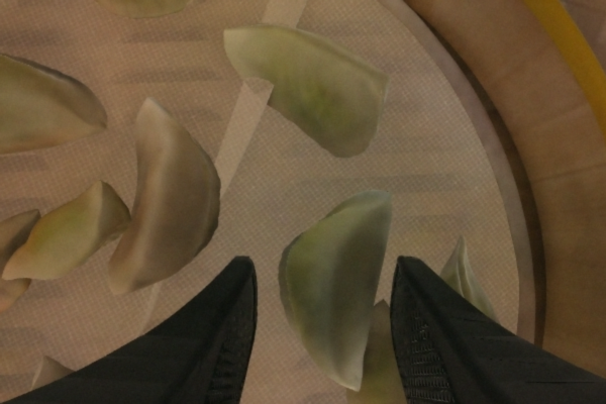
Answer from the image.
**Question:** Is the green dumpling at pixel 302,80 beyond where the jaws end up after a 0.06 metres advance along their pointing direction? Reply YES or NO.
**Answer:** NO.

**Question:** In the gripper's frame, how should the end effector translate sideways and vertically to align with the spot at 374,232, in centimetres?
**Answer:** Right: 1.5 centimetres, up: 1.2 centimetres.

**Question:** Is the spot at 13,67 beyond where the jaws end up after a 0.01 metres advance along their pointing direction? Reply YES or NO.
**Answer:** YES.

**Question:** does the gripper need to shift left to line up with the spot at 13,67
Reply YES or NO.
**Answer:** YES.

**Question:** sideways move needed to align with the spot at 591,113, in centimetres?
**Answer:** Right: 7.0 centimetres.

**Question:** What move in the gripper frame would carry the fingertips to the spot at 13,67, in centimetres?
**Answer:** Left: 8.6 centimetres, up: 5.6 centimetres, forward: 2.6 centimetres.

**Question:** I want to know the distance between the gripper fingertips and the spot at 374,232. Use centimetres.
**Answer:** 2.1 centimetres.

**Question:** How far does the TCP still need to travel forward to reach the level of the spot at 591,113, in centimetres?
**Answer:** 0.8 centimetres.

